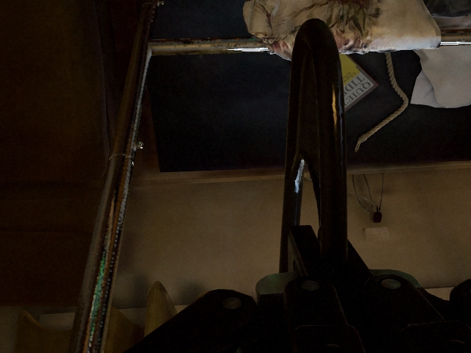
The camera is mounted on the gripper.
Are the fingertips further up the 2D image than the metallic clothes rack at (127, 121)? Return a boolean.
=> False.
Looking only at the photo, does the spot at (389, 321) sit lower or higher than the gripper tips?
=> In the photo, the spot at (389, 321) appears lower than the gripper tips.
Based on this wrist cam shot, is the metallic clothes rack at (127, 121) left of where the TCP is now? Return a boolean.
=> true
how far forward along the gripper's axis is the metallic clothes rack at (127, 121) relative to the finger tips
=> Still 0.413 m.
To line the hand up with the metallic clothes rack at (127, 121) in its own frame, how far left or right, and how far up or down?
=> Shift 0.118 m to the left and 0.038 m down.
